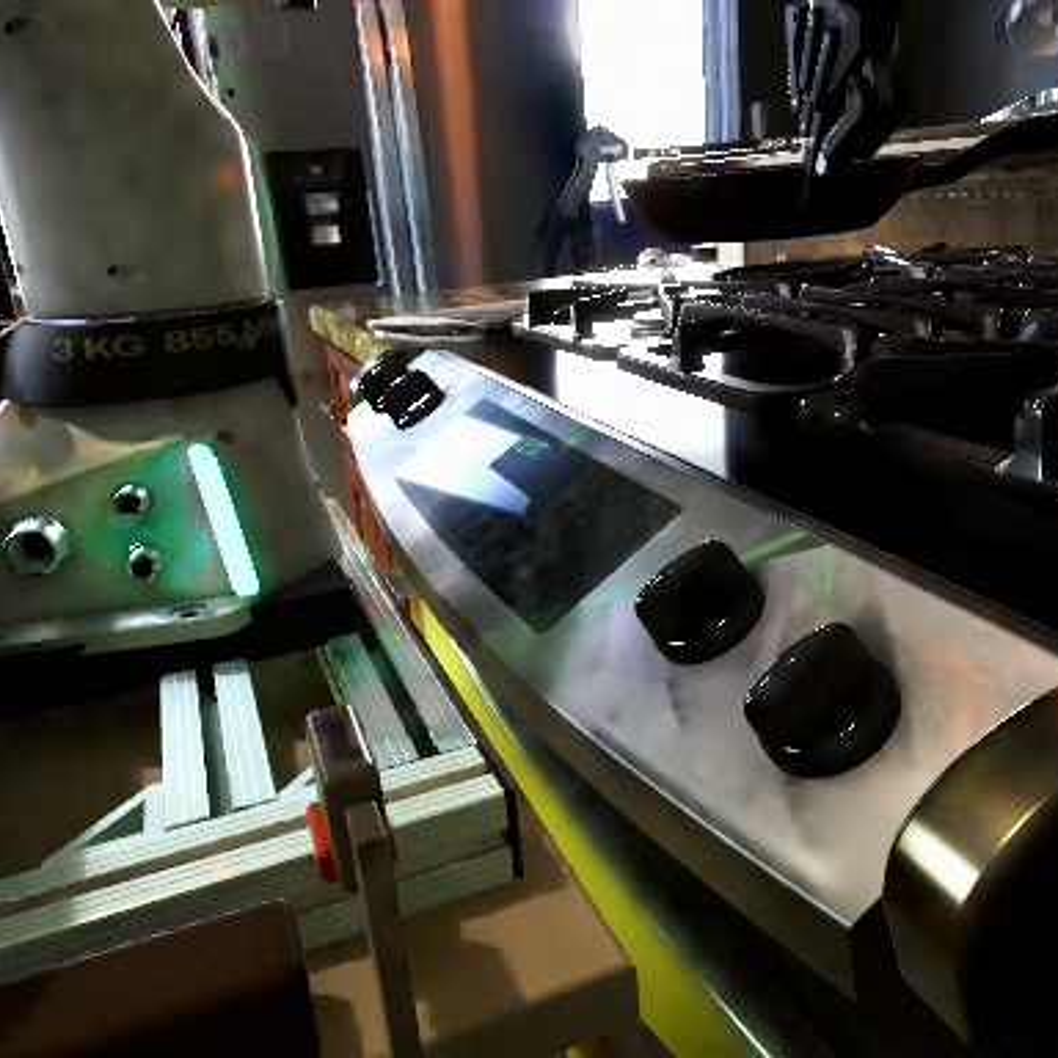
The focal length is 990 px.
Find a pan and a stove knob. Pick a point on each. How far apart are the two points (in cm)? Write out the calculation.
Pan: at (695, 205), depth ≈ 60.6 cm
Stove knob: at (816, 681), depth ≈ 29.5 cm
Offset across the image ≈ 24.5 cm
Depth offset = 60.6 - 29.5 = 31.1 cm
Distance = √(offset across the image² + depth offset²) = √(24.5² + 31.1²) = 39.6 cm
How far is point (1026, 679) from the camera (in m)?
0.281
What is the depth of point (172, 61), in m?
0.415
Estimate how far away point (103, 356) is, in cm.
43.2
